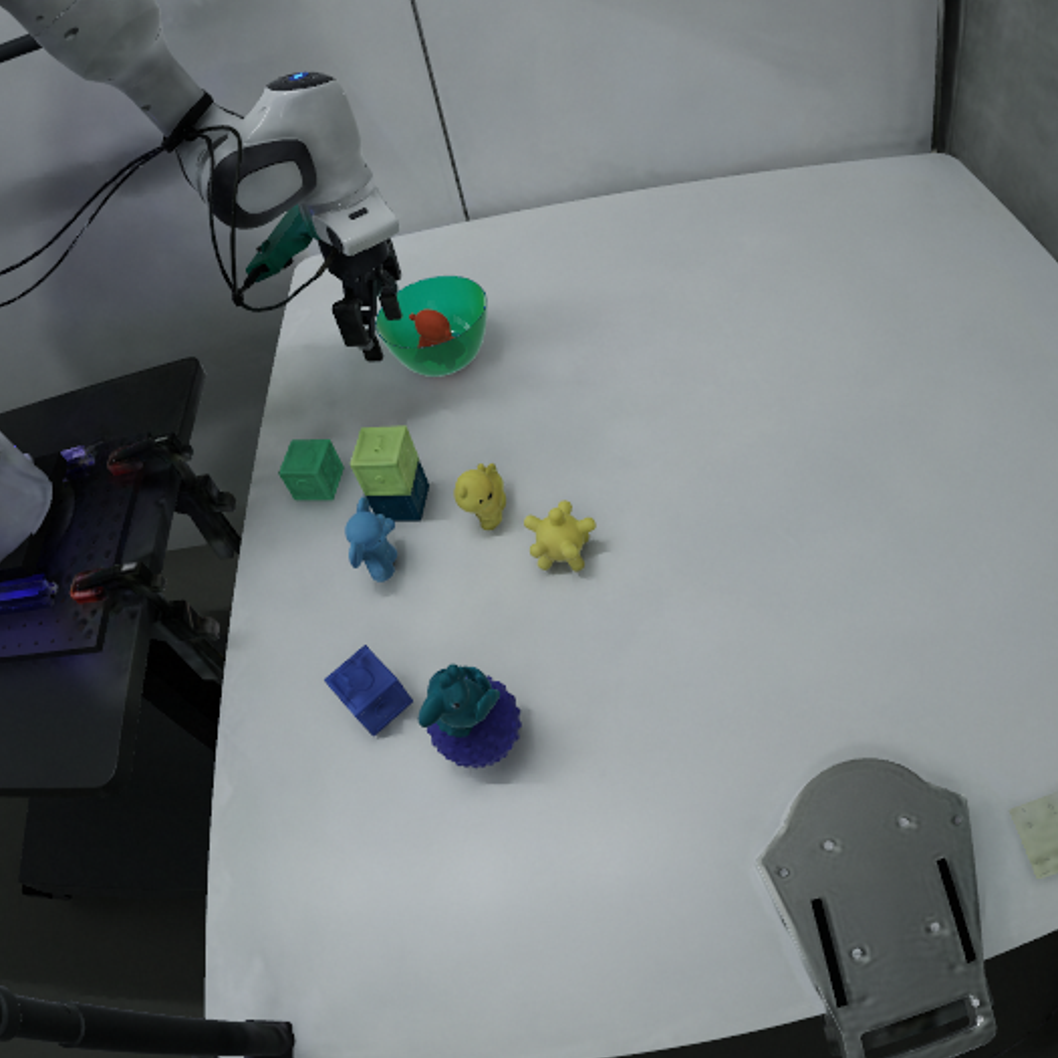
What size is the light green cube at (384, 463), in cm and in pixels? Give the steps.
Real size ≈ 7.4 cm
Edges: (384, 427), (384, 495)
Size in pixels = 495 − 427 = 68 px
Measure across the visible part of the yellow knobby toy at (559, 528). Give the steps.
Real size ≈ 6.3 cm
Edges: (557, 560), (561, 501)
Size in pixels = √((561 − 557)² + (560 − 501)²) = 59 px
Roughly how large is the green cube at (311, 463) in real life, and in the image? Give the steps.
Real size ≈ 7.3 cm
Edges: (311, 439), (311, 499)
Size in pixels = 499 − 439 = 60 px
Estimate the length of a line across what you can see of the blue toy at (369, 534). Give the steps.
Real size ≈ 8.5 cm
Edges: (367, 500), (373, 579)
Size in pixels = √((373 − 367)² + (579 − 500)²) = 79 px
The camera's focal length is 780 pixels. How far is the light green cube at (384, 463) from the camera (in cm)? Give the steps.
Distance from the camera = focal length × real size / size in pixels = 780 × 7.4 / 68 = 84.9 cm
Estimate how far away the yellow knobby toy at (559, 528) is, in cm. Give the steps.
Distance from the camera = focal length × real size / size in pixels = 780 × 6.3 / 59 = 83.3 cm
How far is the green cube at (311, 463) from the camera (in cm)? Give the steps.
Distance from the camera = focal length × real size / size in pixels = 780 × 7.3 / 60 = 94.9 cm
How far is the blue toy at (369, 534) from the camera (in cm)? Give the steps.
Distance from the camera = focal length × real size / size in pixels = 780 × 8.5 / 79 = 83.9 cm
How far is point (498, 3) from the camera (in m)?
1.038
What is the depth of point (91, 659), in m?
0.681
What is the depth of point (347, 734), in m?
0.708
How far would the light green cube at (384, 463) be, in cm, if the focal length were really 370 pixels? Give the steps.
Distance from the camera = focal length × real size / size in pixels = 370 × 7.4 / 68 = 40.3 cm
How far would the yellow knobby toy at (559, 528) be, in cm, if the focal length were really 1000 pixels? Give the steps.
Distance from the camera = focal length × real size / size in pixels = 1000 × 6.3 / 59 = 106.8 cm
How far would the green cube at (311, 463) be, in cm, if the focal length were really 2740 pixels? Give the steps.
Distance from the camera = focal length × real size / size in pixels = 2740 × 7.3 / 60 = 333.4 cm
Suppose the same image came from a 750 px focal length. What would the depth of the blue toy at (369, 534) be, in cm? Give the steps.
Distance from the camera = focal length × real size / size in pixels = 750 × 8.5 / 79 = 80.7 cm
